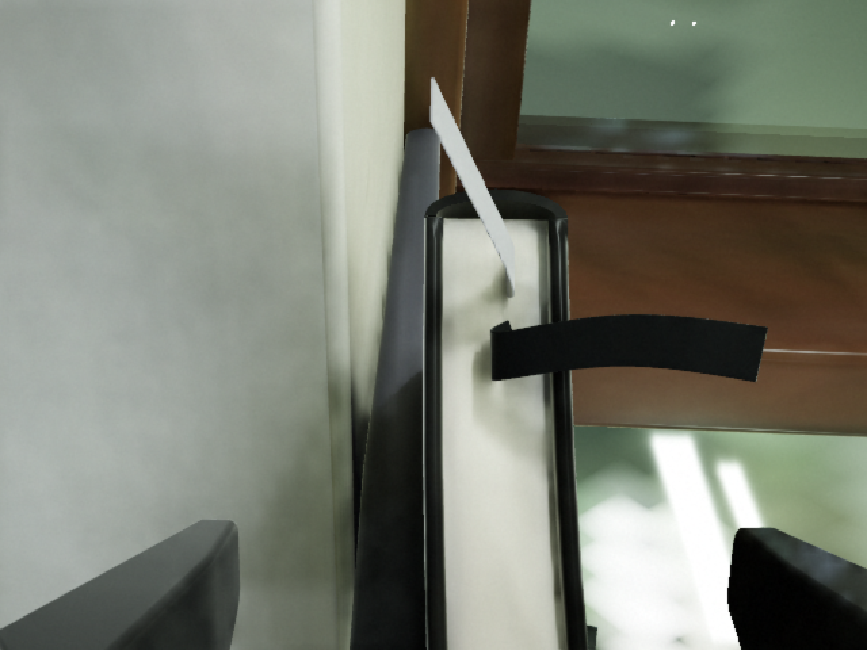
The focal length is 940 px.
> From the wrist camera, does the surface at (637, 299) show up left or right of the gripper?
right
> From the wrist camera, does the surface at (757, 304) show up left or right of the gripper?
right
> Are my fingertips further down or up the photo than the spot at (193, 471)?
down
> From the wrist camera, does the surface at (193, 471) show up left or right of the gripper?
left
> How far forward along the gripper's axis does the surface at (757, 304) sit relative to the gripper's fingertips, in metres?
0.162
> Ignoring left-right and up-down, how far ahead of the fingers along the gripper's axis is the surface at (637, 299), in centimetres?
16.3
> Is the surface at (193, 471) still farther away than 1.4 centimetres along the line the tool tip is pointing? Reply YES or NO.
YES
